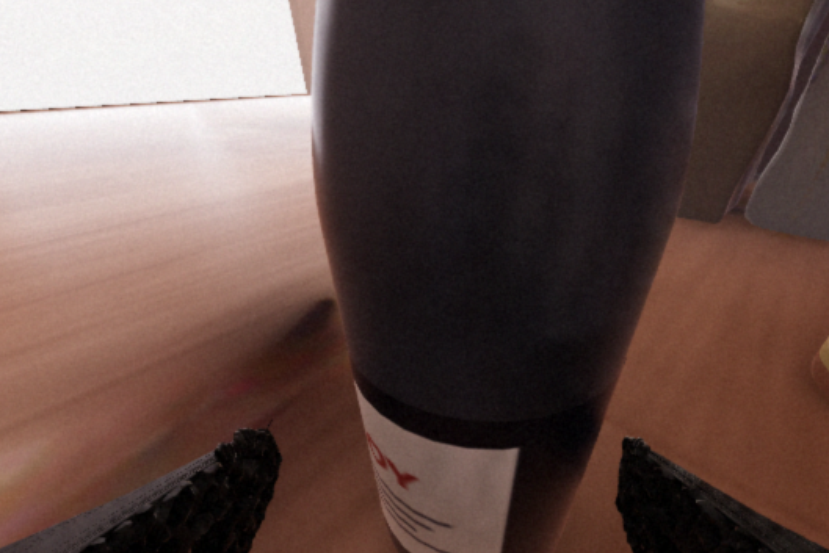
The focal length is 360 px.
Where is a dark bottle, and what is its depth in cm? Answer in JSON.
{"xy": [492, 83], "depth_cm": 3.5}
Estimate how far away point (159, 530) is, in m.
0.061
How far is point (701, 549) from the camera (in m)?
0.065
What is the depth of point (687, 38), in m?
0.039
